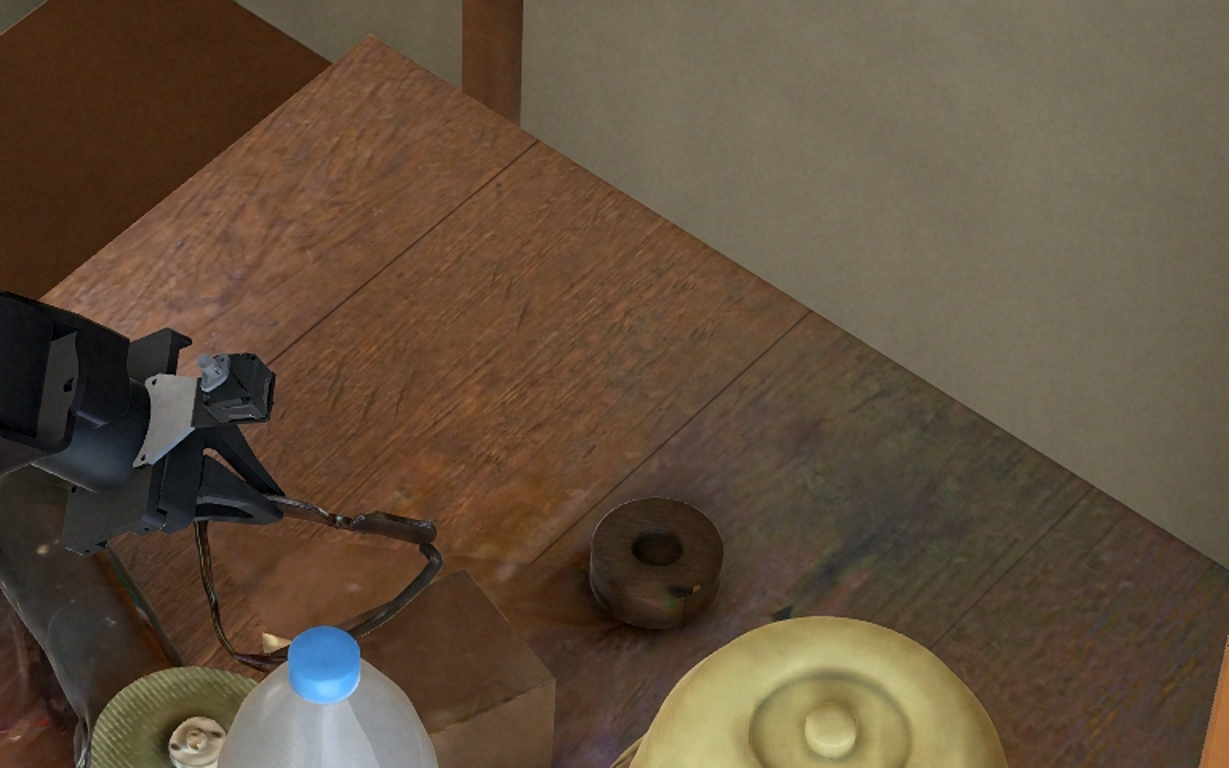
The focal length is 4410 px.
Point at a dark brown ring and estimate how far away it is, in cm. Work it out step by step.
Position in the image: (639, 546)
Endpoints: (590, 563), (722, 563)
Apparent size = 722 - 590 = 132 px
True size ≈ 6.9 cm
Depth = focal length * true size / apparent size = 4410 * 6.9 / 132 = 230.5 cm
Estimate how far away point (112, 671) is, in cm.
220.1
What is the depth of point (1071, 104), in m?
3.05
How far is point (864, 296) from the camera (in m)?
3.34
